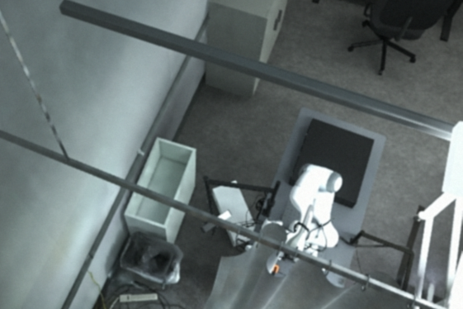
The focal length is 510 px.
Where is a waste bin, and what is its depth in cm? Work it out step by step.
Position in the image: (139, 257)
Endpoints: (123, 250), (178, 271)
Size in the image = √((178 - 123)² + (271 - 250)²) = 59 px
Real size ≈ 39.6 cm
Depth = focal length · real size / size in the image = 510 · 39.6 / 59 = 342.3 cm
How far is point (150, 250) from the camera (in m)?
3.571
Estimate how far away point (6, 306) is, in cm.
218.5
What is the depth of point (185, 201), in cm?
390.4
